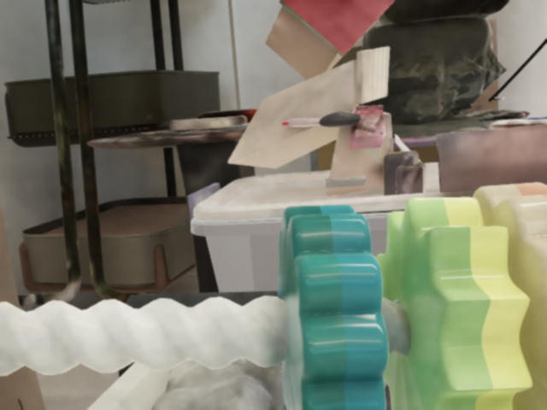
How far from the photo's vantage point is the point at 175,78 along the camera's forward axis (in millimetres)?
1286

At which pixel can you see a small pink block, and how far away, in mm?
(372,122), 794 mm

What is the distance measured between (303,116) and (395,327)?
552 millimetres

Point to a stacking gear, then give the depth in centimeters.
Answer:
[319, 310], 24.8 centimeters

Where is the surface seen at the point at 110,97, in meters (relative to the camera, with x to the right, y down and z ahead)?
(-0.276, -0.182, 1.189)

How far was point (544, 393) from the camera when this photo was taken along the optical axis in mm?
257

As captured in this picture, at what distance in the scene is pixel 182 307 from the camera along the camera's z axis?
0.28 metres

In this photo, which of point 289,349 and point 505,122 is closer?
point 289,349

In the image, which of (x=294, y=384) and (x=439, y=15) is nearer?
(x=294, y=384)

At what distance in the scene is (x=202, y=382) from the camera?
1.356ft

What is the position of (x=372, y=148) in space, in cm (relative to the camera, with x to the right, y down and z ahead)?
(11.6, -6.7, 82.6)

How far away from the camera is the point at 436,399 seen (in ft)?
0.85

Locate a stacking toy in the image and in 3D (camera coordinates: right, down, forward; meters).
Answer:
[57,336], at (-0.083, 0.051, 0.268)

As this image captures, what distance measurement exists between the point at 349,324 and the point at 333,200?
511 millimetres

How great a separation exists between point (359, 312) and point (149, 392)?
0.18m

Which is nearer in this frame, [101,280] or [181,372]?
[181,372]

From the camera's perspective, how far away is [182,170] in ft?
3.49

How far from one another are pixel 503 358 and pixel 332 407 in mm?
65

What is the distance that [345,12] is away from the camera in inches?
31.71

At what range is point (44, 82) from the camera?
121.7 cm
